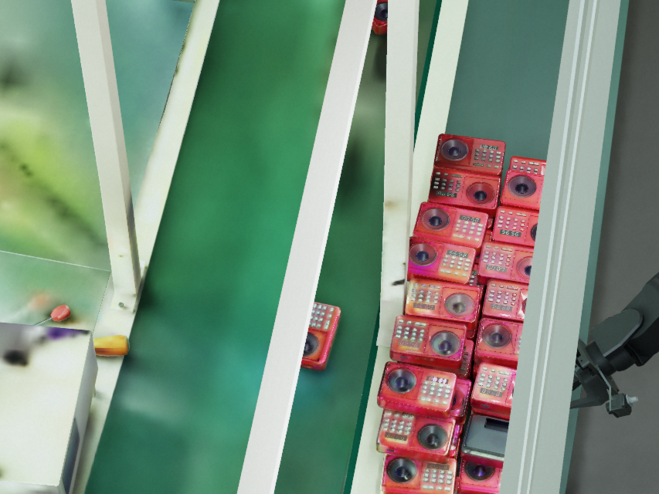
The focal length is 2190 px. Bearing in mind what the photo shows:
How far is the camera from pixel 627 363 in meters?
3.201

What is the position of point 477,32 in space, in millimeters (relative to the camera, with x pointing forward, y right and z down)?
(3923, 266, -386)

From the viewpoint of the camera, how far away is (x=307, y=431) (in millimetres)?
3454

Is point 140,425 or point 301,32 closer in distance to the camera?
point 140,425

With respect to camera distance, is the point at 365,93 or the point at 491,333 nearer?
the point at 491,333

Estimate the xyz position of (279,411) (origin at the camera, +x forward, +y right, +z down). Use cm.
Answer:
(210.0, -4.8, 15.8)

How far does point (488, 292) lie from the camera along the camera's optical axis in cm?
344.1

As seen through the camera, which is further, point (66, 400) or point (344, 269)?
point (344, 269)

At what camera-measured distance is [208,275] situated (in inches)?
142.83

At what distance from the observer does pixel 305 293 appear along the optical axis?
2.178m

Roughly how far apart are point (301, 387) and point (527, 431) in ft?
7.012

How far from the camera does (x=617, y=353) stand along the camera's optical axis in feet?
10.467

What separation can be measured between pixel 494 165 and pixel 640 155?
3.866 feet

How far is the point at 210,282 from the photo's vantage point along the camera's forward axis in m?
3.620

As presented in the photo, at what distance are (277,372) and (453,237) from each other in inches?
55.38

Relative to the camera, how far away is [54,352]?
3344 millimetres

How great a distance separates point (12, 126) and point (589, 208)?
1.954 m
